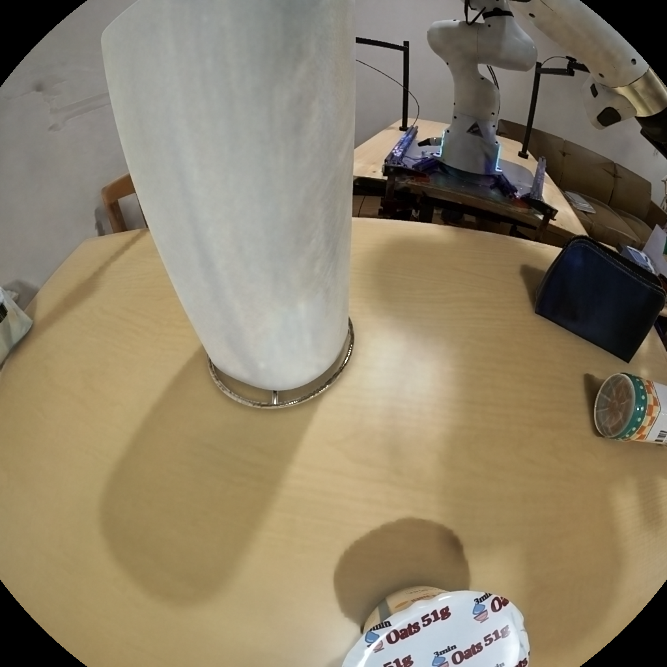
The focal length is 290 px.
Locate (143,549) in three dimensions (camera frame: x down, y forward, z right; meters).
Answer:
(0.185, 0.156, -0.163)

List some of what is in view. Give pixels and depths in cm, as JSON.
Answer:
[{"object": "dark blue pouch", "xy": [627, 290], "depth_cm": 19.7}, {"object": "white paper towel roll", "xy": [238, 106], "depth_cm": 7.8}]

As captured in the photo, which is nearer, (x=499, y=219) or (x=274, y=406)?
(x=274, y=406)

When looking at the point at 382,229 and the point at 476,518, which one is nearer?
the point at 476,518

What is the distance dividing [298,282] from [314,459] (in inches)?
5.55

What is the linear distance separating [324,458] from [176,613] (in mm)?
194

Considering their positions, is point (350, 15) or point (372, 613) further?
point (372, 613)

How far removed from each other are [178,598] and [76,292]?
0.543 meters

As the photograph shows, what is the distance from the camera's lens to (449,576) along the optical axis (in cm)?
14.4

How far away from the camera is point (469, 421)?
8.81 inches

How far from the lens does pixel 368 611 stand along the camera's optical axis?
0.133 metres

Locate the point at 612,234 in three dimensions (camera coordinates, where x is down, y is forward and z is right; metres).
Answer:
(-0.670, 1.182, 1.883)

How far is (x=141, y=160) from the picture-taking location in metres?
0.097

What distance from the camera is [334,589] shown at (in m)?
0.147

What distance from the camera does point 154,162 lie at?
0.095 meters

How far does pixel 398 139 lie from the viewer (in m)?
0.897

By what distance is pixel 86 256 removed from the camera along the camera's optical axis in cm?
48.2

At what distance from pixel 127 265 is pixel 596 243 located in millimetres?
713
